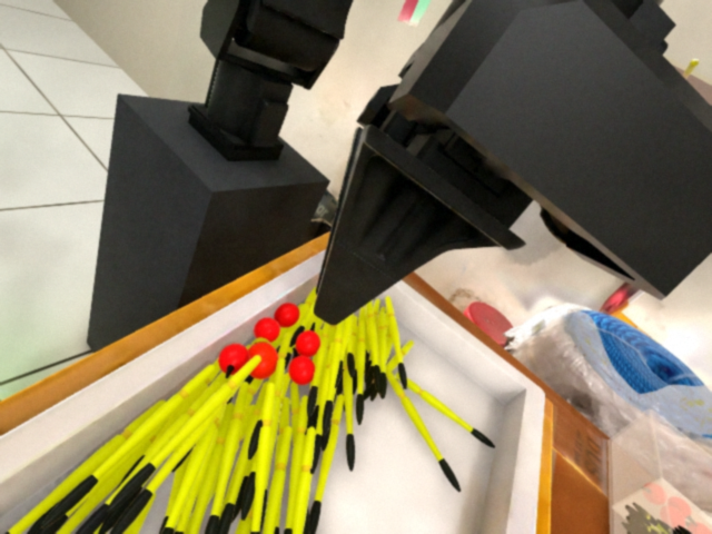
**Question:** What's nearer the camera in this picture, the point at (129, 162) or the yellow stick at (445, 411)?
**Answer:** The yellow stick at (445, 411).

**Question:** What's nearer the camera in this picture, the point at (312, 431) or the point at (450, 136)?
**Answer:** The point at (450, 136).

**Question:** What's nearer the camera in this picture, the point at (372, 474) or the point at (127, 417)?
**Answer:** The point at (127, 417).

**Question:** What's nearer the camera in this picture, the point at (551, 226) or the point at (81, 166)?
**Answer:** The point at (551, 226).

